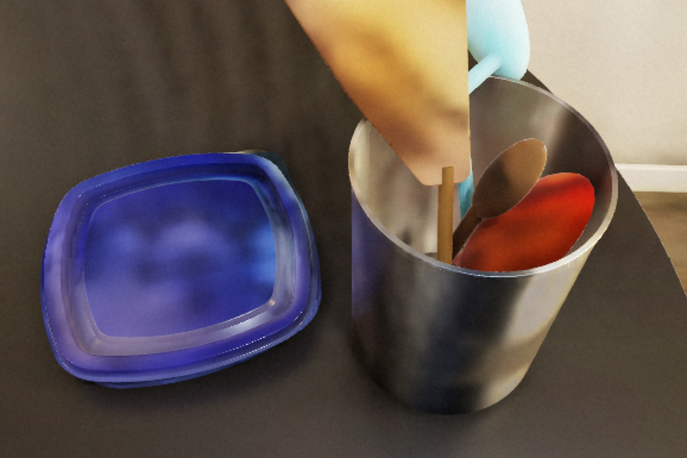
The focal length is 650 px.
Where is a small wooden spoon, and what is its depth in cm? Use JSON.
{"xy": [524, 167], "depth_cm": 29.8}
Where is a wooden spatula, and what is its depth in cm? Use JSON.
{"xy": [390, 63], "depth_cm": 30.7}
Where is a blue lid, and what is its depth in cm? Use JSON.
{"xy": [220, 290], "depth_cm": 42.7}
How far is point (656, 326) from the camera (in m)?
0.47
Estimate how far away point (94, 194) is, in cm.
46.5
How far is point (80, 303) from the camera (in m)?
0.42
